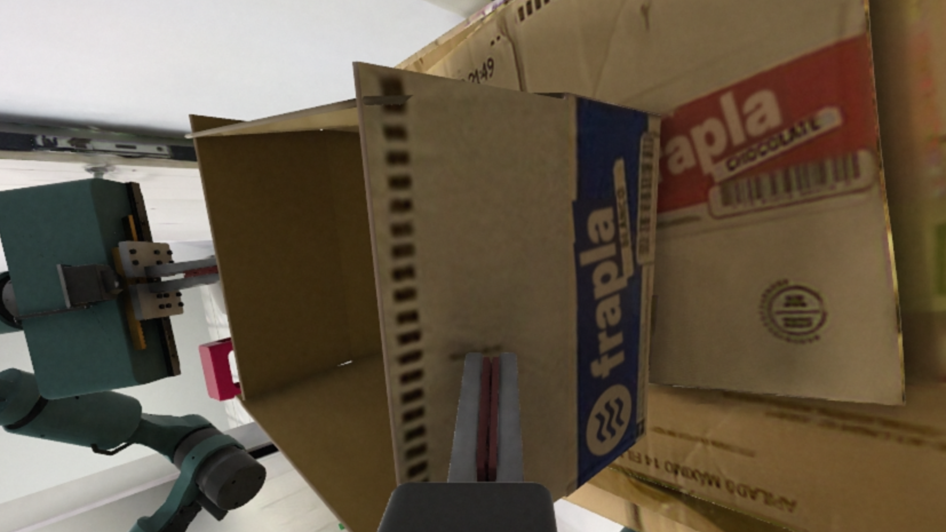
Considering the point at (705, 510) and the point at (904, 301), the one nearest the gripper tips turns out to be the point at (904, 301).
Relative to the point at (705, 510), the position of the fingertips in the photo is higher.
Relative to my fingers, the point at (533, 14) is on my right.
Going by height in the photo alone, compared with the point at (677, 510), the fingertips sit higher.
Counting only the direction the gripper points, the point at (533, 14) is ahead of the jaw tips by 251 mm.
